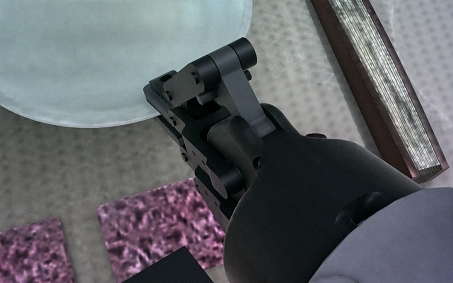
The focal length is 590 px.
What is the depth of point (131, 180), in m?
0.377
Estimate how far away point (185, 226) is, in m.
0.368
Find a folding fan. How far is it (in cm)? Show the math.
Pixel: (378, 66)
Endpoints: (354, 97), (406, 74)
Size in pixels = √((406 − 354)² + (97 − 74)²) = 57 px
Actual size ≈ 3.8 cm
Distance = focal length × actual size ÷ size in pixels = 590 × 3.8 ÷ 57 = 39.3 cm
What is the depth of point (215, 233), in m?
0.368
